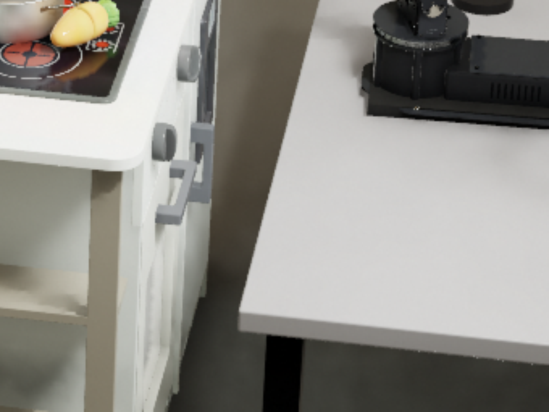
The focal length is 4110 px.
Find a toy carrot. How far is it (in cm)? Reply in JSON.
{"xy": [65, 36], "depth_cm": 413.4}
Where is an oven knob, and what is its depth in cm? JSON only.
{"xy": [184, 62], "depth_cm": 426.9}
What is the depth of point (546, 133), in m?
4.28
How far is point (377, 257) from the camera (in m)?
4.04
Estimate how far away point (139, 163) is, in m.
3.98
